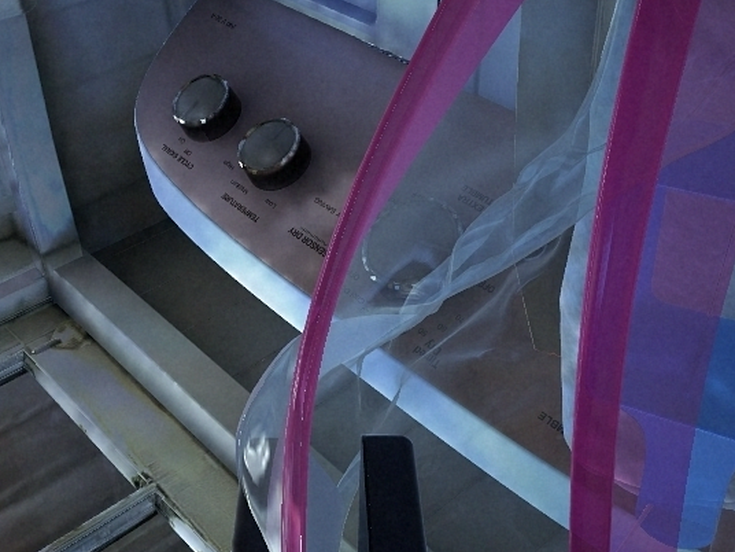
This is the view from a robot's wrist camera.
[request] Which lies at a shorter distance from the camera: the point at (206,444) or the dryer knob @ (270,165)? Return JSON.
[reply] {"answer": "dryer knob @ (270,165)"}
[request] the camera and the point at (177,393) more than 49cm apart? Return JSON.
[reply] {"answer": true}
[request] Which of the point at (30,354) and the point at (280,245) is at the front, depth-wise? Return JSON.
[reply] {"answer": "point at (280,245)"}
